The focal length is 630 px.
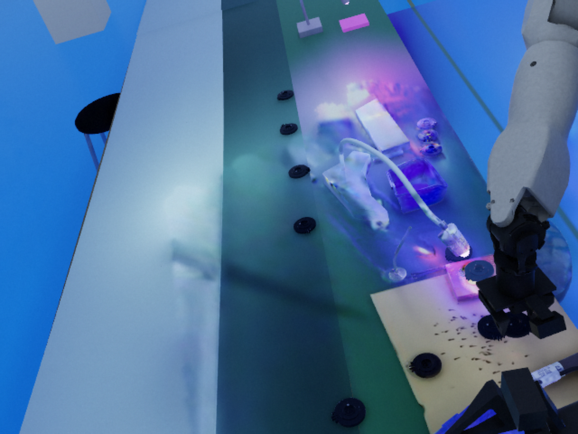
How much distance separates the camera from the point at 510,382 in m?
0.516

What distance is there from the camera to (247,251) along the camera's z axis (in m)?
1.471

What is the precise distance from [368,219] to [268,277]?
0.267 metres

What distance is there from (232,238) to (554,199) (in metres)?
0.802

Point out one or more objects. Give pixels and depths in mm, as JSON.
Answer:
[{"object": "lamp", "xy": [454, 236], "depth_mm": 1149}, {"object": "black disc", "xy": [346, 410], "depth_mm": 1071}, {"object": "green conveyor belt", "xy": [263, 343], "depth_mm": 1242}, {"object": "white box", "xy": [371, 118], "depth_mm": 1739}, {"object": "dark disc", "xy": [484, 271], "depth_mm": 1202}]

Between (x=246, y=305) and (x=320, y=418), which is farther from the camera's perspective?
(x=246, y=305)

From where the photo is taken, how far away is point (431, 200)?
1.421 meters

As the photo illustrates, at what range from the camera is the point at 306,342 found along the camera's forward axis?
121.6cm

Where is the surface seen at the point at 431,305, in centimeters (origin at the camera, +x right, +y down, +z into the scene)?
(27.2, 16.9, 120.2)

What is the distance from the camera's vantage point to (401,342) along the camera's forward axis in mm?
1153

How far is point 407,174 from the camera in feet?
4.907

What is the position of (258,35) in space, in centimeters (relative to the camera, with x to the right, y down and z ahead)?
(-11.9, -71.4, 247.5)

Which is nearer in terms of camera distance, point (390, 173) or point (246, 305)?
point (246, 305)

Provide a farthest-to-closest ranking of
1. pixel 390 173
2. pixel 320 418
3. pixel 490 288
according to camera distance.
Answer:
pixel 390 173 > pixel 320 418 > pixel 490 288

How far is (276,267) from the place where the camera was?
140.4 cm

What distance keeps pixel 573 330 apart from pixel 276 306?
564 mm

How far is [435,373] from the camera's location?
1077mm
